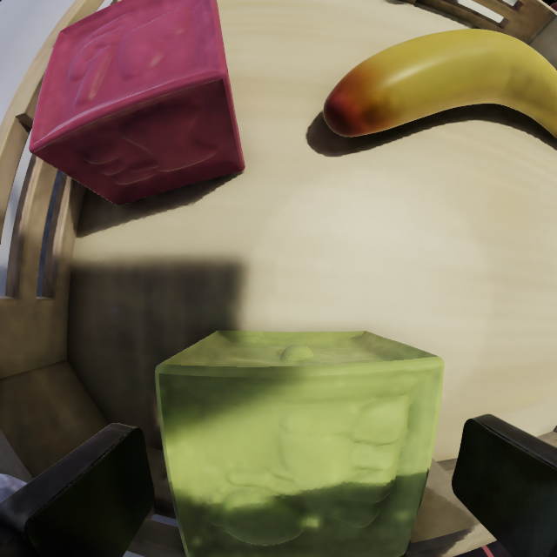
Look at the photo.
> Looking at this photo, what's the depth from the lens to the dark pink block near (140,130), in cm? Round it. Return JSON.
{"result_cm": 6}
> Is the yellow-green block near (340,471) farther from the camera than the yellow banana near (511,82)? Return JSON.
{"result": false}
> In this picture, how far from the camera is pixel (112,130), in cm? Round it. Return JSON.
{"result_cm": 6}
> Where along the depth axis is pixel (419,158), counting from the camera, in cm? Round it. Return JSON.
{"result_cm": 10}
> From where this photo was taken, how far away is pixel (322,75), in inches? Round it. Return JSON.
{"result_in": 4}
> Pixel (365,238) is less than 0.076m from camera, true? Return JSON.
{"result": false}
